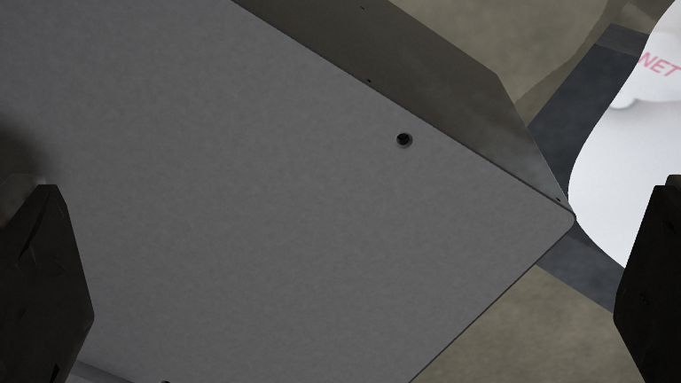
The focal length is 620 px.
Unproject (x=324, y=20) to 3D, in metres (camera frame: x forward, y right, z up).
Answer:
(0.438, -0.012, 0.121)

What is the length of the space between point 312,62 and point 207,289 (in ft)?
0.672

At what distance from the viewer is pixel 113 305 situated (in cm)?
49.3

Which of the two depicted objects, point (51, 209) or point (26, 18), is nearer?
point (51, 209)

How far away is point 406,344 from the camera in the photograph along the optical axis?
0.514 metres

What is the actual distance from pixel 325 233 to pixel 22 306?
0.385m

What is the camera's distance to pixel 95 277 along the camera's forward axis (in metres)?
0.477

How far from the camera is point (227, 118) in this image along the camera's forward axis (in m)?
0.405

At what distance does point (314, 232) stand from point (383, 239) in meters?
0.051

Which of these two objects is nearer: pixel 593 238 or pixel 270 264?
pixel 270 264

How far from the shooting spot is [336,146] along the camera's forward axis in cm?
41.5

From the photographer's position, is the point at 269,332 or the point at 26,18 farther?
the point at 269,332

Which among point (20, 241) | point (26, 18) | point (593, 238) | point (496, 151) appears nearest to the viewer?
point (20, 241)

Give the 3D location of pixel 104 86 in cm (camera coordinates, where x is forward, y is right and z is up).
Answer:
(39.3, -15.0, 6.7)

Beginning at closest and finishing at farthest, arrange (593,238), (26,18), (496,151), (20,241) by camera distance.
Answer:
(20,241) → (26,18) → (496,151) → (593,238)

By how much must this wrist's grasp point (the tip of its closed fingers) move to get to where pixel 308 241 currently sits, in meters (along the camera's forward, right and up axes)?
(0.372, -0.026, -0.028)

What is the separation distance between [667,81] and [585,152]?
10.7cm

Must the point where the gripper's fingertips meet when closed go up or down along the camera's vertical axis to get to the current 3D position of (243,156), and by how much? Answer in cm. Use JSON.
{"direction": "up", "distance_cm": 3.3}

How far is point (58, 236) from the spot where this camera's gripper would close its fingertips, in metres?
0.039

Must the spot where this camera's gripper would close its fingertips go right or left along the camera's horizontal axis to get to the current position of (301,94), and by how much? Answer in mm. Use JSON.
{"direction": "left", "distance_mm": 27}

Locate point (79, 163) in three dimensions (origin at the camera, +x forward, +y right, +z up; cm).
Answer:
(42.3, -17.9, 1.9)

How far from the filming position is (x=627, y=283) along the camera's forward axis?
8.7cm

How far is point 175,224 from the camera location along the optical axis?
0.450 metres

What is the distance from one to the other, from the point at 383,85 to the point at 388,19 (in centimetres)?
18.1

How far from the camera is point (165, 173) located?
0.427 meters

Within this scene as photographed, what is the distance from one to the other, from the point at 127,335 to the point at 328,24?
0.983ft

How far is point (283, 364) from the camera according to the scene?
1.731 ft
